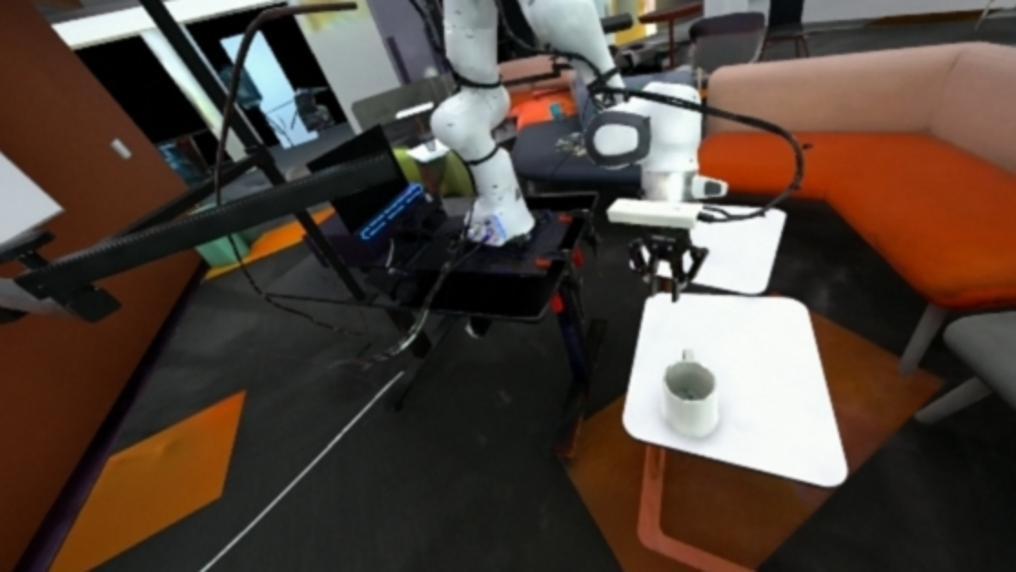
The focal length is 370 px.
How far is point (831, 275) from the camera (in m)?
1.703
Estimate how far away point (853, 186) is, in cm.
145.3
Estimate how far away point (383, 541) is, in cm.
121.7
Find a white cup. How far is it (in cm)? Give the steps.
Pixel: (701, 425)
Endpoints: (690, 349), (690, 436)
Size in the image = 436 − 349 = 87 px
True size ≈ 15.1 cm
Depth = focal length × true size / size in the image = 370 × 15.1 / 87 = 64.2 cm
